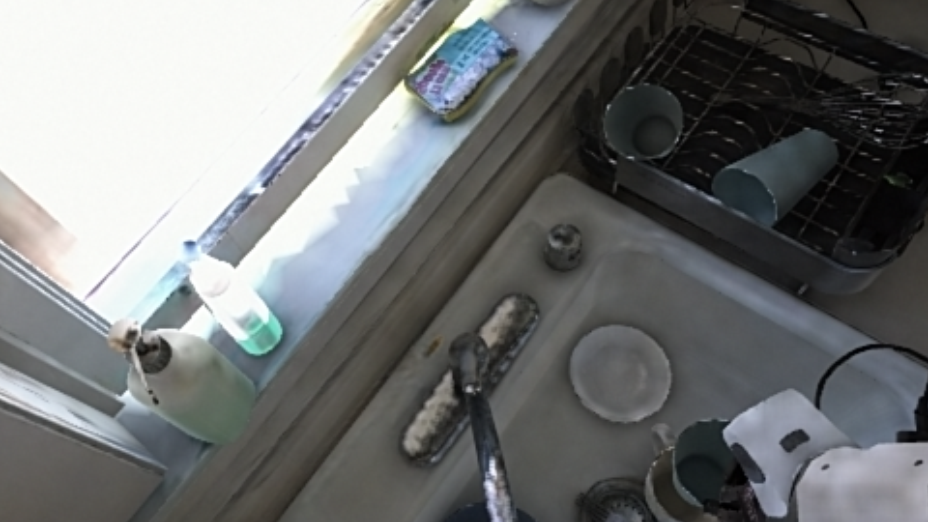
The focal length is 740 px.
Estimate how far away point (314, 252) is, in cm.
74.6
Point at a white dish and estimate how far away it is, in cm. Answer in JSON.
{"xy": [619, 372], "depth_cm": 107.3}
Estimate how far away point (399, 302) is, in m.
0.895
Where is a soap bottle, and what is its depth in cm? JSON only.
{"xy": [209, 275], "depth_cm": 59.6}
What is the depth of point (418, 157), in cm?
77.7
